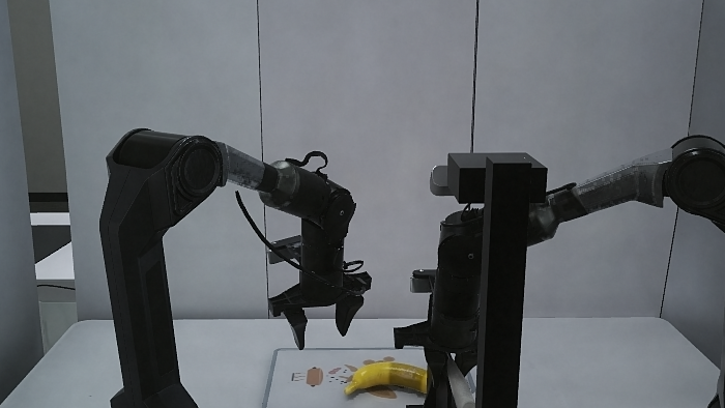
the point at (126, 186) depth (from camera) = 65.6 centimetres
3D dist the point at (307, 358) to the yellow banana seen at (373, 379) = 15.8 centimetres
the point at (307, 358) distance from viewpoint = 125.6 centimetres
